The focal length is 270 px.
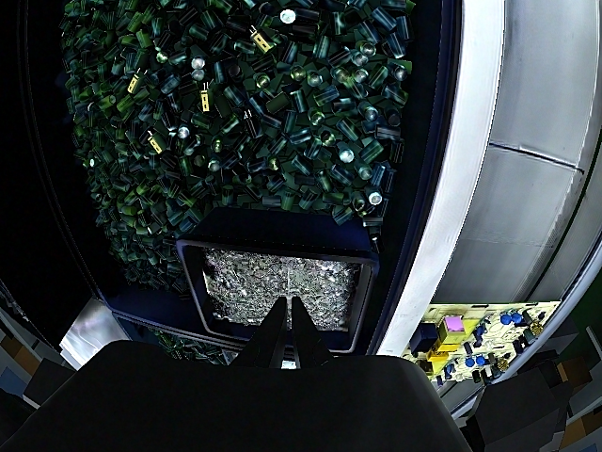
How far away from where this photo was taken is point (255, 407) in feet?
0.062

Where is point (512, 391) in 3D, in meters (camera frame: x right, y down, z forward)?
(0.065, 0.051, 0.052)

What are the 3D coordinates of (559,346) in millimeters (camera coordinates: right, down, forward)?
(460, 214, 278)

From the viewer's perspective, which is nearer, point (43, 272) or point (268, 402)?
point (268, 402)

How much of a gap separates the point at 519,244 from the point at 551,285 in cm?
5.4

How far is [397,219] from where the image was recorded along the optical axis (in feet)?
0.495

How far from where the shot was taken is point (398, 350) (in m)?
0.188

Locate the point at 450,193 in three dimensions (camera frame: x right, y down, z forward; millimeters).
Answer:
(72, -16, 115)

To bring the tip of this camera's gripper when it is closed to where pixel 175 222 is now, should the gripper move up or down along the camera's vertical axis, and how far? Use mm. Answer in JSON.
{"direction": "up", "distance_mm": 43}

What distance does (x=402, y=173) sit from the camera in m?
0.145

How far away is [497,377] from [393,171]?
25.2 centimetres

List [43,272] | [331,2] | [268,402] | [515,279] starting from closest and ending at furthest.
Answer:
[268,402], [331,2], [43,272], [515,279]

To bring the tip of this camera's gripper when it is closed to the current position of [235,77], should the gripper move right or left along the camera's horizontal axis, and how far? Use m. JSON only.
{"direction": "left", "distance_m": 0.033}

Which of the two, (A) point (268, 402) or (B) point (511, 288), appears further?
(B) point (511, 288)

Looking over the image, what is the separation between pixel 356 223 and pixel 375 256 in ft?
0.130

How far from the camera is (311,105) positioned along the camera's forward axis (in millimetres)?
151

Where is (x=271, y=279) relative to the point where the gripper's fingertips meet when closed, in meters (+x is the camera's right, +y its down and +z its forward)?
(-0.014, -0.004, 0.044)

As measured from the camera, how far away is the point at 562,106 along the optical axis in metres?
0.119

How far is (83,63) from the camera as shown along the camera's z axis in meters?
0.124

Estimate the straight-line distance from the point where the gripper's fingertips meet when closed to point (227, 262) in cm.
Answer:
6.6

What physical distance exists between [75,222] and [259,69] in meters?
0.204

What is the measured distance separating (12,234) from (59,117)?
103mm

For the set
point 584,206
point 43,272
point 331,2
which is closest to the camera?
point 331,2

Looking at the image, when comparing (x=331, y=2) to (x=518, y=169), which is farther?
(x=518, y=169)

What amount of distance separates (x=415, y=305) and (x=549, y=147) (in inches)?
6.66

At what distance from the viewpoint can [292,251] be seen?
14.6 centimetres

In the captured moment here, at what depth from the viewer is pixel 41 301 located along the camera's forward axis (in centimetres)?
14.9
